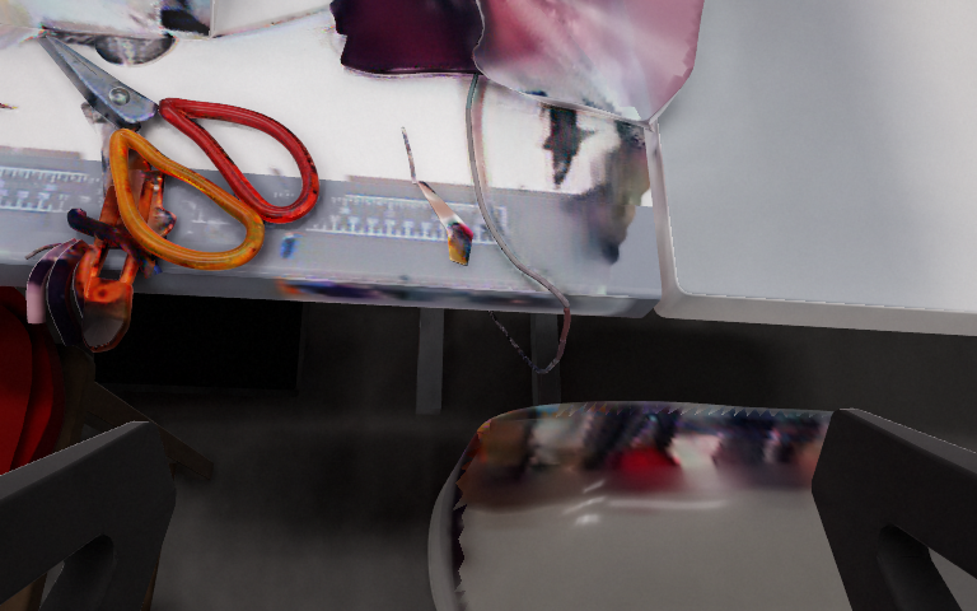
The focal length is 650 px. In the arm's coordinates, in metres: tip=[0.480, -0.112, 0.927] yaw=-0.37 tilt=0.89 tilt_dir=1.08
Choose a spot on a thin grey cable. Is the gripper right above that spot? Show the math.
Thin grey cable: at (473, 167)
Going straight down, the gripper lands at: (391, 566)
Error right in the picture ≈ 0.026 m
Error up in the picture ≈ 0.206 m
Picture right, in the arm's axes = (cos(yaw), sin(yaw)) = (cos(-0.37), sin(-0.37)) = (0.932, -0.362)
Picture up, in the arm's axes = (-sin(yaw), cos(yaw)) = (0.362, 0.932)
Move = error right × picture right + error up × picture up = 0.026 × (0.932, -0.362) + 0.206 × (0.362, 0.932) = (0.099, 0.183) m
New position = tip + move = (0.480, -0.112) + (0.099, 0.183) = (0.579, 0.071) m
Length of the move = √(0.099² + 0.183²) = 0.208 m
Lined up (within 0.02 m)? 0.208 ≥ 0.02, so no
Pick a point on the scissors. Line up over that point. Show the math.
Scissors: at (134, 107)
Going straight down, the gripper lands at: (391, 566)
Error right in the picture ≈ -0.162 m
Error up in the picture ≈ 0.221 m
Picture right, in the arm's axes = (cos(yaw), sin(yaw)) = (cos(-0.37), sin(-0.37)) = (0.932, -0.362)
Picture up, in the arm's axes = (-sin(yaw), cos(yaw)) = (0.362, 0.932)
Move = error right × picture right + error up × picture up = -0.162 × (0.932, -0.362) + 0.221 × (0.362, 0.932) = (-0.071, 0.265) m
New position = tip + move = (0.480, -0.112) + (-0.071, 0.265) = (0.409, 0.153) m
Length of the move = √((-0.071)² + 0.265²) = 0.274 m
Lined up to begin with (within 0.02 m)? 0.274 ≥ 0.02, so no
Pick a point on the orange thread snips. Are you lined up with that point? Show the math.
Orange thread snips: at (94, 292)
Going straight down, the gripper lands at: (391, 566)
Error right in the picture ≈ -0.160 m
Error up in the picture ≈ 0.113 m
Picture right, in the arm's axes = (cos(yaw), sin(yaw)) = (cos(-0.37), sin(-0.37)) = (0.932, -0.362)
Picture up, in the arm's axes = (-sin(yaw), cos(yaw)) = (0.362, 0.932)
Move = error right × picture right + error up × picture up = -0.160 × (0.932, -0.362) + 0.113 × (0.362, 0.932) = (-0.108, 0.163) m
New position = tip + move = (0.480, -0.112) + (-0.108, 0.163) = (0.372, 0.051) m
Length of the move = √((-0.108)² + 0.163²) = 0.196 m
Lined up (within 0.02 m)? 0.196 ≥ 0.02, so no
